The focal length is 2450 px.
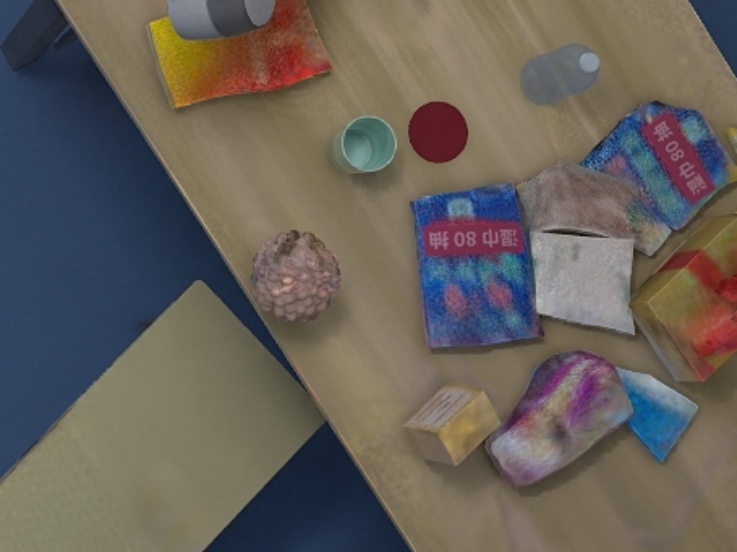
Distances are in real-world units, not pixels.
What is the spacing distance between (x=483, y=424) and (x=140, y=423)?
0.603 meters

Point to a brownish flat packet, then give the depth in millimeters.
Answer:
(556, 201), 3639 millimeters

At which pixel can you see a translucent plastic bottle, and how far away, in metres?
(561,83), 3.515 metres

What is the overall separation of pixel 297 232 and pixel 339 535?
101.5cm

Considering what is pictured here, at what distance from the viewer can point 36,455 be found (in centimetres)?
373.1

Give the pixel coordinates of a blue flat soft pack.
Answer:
(477, 269)

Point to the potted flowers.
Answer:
[305,264]

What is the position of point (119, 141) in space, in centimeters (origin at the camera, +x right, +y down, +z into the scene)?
(-43.0, -23.2, 423.5)

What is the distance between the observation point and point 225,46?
3.526 m

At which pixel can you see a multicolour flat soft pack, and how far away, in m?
[660,138], 3.692 m

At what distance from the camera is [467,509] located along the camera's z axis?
3607 millimetres

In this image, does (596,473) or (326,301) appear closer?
(326,301)

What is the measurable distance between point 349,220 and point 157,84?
0.341 m

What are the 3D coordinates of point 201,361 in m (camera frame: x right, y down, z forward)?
(-0.258, 0.133, 3.804)

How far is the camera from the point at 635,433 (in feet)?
12.035

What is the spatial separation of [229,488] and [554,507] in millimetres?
518

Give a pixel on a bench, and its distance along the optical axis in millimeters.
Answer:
(88, 502), 3746 millimeters

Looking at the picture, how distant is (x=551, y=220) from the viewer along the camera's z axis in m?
3.634

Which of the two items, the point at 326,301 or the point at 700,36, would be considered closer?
the point at 326,301

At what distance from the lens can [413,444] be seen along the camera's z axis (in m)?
3.579

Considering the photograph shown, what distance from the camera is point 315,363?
355.9 centimetres

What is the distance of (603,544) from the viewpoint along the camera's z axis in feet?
12.005
